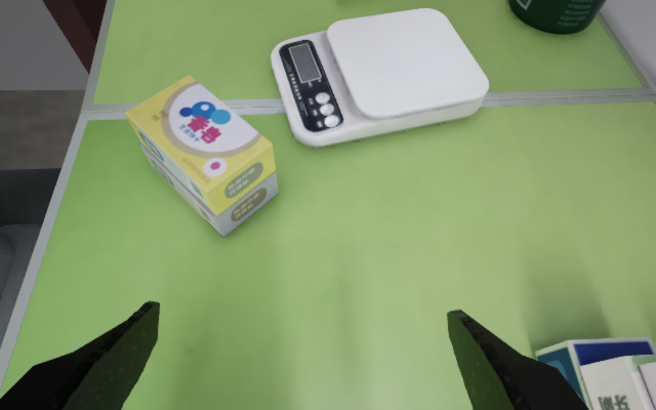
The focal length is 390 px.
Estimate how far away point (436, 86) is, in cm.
36.3
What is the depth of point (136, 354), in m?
0.103
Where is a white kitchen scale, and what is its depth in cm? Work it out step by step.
Pixel: (337, 96)
Endpoints: (281, 93), (472, 55)
Size in pixels = √((472 - 281)² + (93 - 55)²) = 195 px
Actual size ≈ 19.2 cm
Depth = focal length × actual size / size in pixels = 390 × 19.2 / 195 = 38.4 cm
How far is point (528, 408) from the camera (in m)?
0.074
